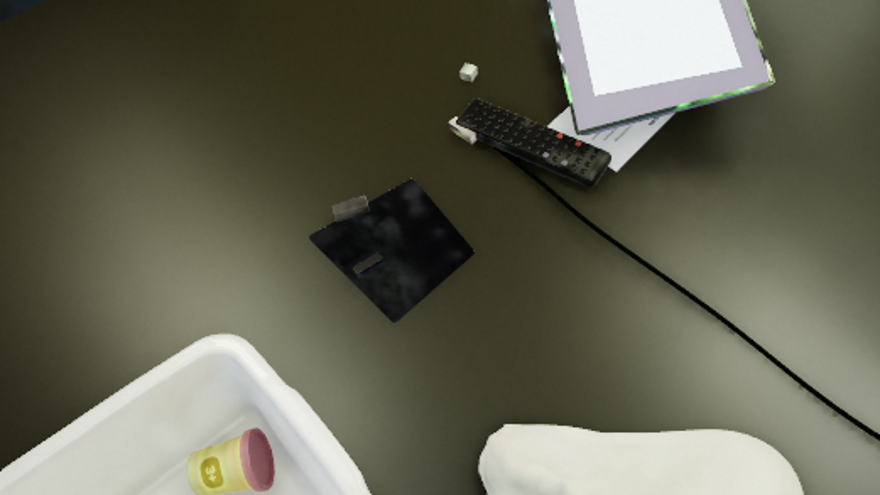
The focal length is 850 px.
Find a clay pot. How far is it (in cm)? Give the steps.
Location: (225, 463)
Endpoints: (187, 473), (241, 463)
Size in pixels = sqrt((241 - 187)^2 + (473 - 463)^2) = 55 px
Real size: about 4.6 cm
Depth = focal length * real size / size in pixels = 850 * 4.6 / 55 = 71.1 cm
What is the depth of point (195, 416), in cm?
70.8
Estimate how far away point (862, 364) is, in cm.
75.5
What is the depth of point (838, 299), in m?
0.788
